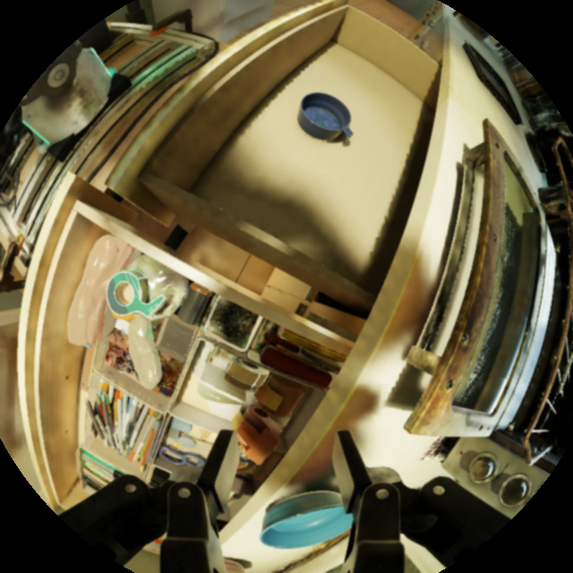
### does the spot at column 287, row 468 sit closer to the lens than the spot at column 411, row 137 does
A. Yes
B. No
A

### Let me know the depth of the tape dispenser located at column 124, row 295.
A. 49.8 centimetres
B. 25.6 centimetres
B

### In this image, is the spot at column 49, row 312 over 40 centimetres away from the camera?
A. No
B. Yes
A

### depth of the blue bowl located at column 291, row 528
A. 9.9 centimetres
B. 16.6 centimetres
B

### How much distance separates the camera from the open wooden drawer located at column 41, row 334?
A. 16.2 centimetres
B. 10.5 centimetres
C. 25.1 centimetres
A

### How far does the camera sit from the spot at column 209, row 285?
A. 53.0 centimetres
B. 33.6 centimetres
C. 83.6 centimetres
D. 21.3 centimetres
D

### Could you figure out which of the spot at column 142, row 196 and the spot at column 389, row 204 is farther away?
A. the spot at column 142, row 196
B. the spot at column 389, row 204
B

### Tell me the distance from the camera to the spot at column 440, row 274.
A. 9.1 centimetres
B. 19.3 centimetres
B

